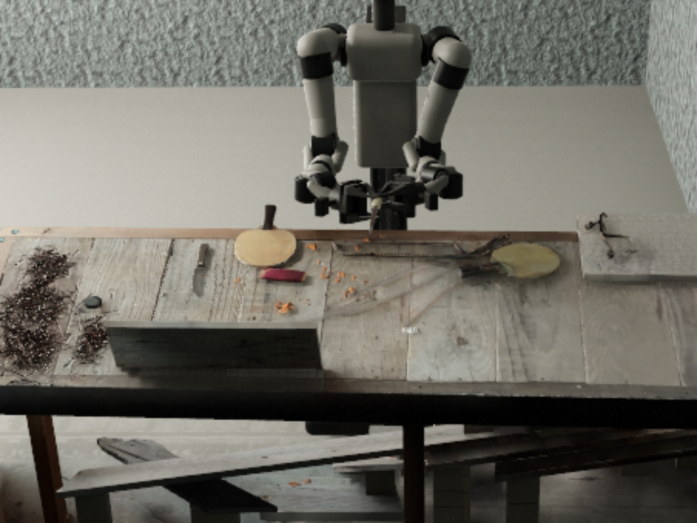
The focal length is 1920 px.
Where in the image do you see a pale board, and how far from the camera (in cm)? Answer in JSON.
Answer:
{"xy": [691, 246], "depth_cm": 471.2}

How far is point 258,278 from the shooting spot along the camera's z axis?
15.379 ft

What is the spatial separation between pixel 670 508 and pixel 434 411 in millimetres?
1297

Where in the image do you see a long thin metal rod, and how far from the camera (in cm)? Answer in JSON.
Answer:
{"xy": [349, 253], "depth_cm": 474.8}

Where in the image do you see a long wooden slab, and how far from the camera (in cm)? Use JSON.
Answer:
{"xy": [104, 479], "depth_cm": 496.9}

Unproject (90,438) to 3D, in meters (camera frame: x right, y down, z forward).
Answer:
(-0.759, 0.521, 5.671)

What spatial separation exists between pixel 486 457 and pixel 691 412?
0.793m

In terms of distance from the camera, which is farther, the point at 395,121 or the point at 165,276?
the point at 395,121

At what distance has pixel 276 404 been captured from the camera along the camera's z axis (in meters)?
4.329

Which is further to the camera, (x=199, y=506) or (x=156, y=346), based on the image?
(x=199, y=506)

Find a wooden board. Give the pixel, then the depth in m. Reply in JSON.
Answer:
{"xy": [164, 354], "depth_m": 4.329}

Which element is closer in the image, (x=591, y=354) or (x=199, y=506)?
(x=591, y=354)

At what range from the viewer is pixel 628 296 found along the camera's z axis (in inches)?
180.09

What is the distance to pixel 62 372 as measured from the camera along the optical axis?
14.396ft

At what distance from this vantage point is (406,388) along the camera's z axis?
4.302 metres

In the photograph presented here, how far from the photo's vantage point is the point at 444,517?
16.649 ft

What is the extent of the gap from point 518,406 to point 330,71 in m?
1.153

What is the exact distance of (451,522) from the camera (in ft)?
16.676

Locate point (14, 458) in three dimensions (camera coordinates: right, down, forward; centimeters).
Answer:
(-96.9, 57.3, 560.4)

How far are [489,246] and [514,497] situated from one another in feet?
2.317

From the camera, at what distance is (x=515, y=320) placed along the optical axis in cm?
450.8
